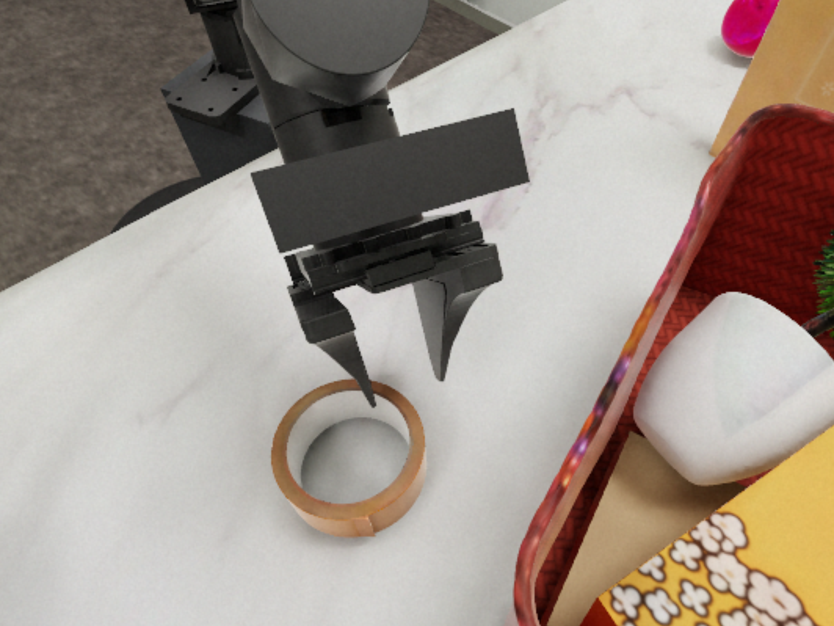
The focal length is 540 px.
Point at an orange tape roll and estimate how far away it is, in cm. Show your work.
Pixel: (336, 407)
Endpoints: (348, 379), (348, 538)
Span in the image = 538 − 379 = 159 px
True span ≈ 10.0 cm
Depth = focal length × true span ÷ span in the image = 540 × 10.0 ÷ 159 = 34.0 cm
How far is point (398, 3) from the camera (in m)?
0.17
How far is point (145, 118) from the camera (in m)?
1.69
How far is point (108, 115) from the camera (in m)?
1.69
